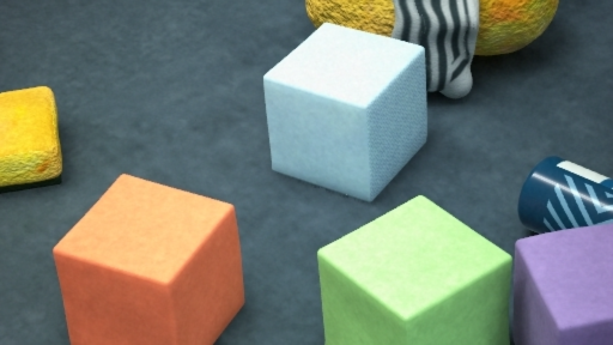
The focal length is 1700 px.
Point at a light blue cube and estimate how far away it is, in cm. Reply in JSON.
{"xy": [326, 97], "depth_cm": 96.8}
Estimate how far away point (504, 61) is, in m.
1.110
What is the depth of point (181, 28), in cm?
116.7
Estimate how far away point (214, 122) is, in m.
1.074
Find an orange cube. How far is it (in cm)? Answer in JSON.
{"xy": [159, 256], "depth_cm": 85.9}
